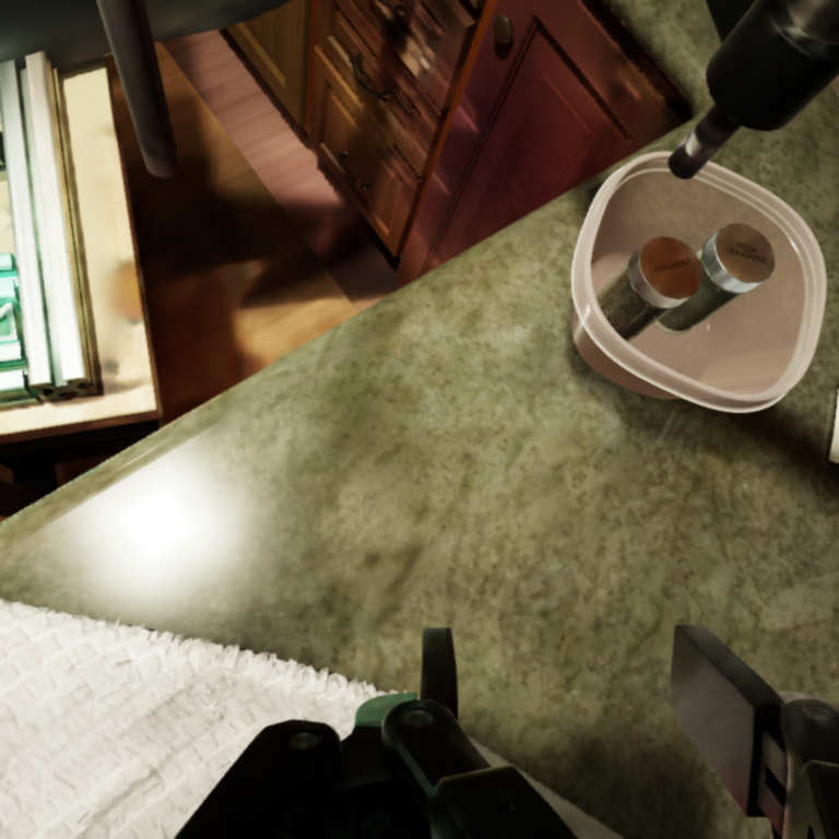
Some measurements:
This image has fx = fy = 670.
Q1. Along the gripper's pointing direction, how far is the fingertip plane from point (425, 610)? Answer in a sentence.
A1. Looking down the gripper's axis, the fingertips are behind point (425, 610) by 25.5 cm.

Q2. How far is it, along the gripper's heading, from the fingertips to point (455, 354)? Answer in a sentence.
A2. Depth-wise, along the approach, point (455, 354) lies in front of the fingers by 32.5 cm.

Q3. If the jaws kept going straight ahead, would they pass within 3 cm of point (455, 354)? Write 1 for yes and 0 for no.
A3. 0

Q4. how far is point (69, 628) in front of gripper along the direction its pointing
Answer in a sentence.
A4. Measured along the approach axis, the fingertips are short of point (69, 628) by 19.2 cm.

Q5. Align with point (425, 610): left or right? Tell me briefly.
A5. Relative to the gripper, point (425, 610) is on the left.

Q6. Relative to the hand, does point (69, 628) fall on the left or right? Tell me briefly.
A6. Measured against the claw, point (69, 628) lies left.

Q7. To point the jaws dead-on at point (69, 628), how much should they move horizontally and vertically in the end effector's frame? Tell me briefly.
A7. You'd move 21.6 cm left and 7.4 cm down.

